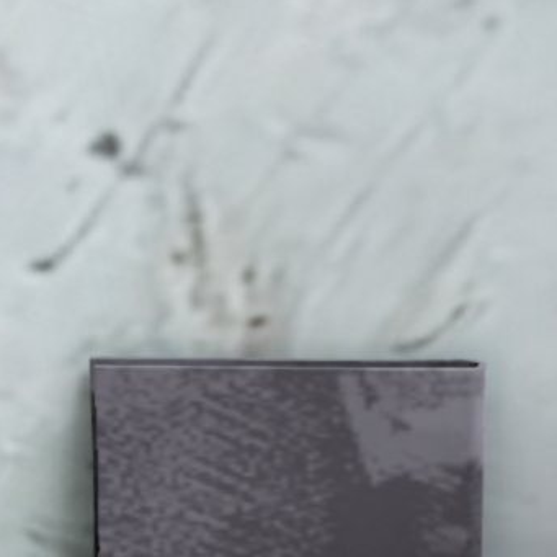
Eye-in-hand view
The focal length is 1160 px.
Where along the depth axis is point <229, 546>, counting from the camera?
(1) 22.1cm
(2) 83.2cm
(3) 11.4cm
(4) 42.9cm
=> 3
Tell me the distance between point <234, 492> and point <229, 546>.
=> 0.6cm
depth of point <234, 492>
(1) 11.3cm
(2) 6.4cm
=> 1
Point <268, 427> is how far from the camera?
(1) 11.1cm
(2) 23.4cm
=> 1
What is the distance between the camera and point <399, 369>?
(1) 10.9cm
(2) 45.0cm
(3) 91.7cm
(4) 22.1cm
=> 1
